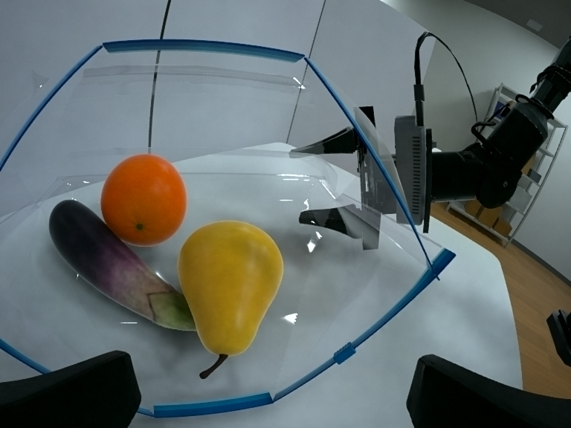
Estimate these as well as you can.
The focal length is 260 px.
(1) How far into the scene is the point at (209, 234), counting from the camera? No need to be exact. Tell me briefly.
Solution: About 15 cm from the camera.
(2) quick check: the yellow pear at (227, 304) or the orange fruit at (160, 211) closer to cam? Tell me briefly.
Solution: Looks like the yellow pear.
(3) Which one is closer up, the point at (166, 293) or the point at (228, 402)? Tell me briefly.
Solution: The nearer one is the point at (228, 402).
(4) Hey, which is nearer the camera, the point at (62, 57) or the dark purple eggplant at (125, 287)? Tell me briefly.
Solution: the dark purple eggplant at (125, 287)
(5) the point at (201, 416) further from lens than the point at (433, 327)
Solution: nope
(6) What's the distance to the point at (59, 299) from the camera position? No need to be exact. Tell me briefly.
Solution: Maybe 14 cm.
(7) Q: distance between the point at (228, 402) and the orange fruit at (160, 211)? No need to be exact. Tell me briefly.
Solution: About 13 cm.
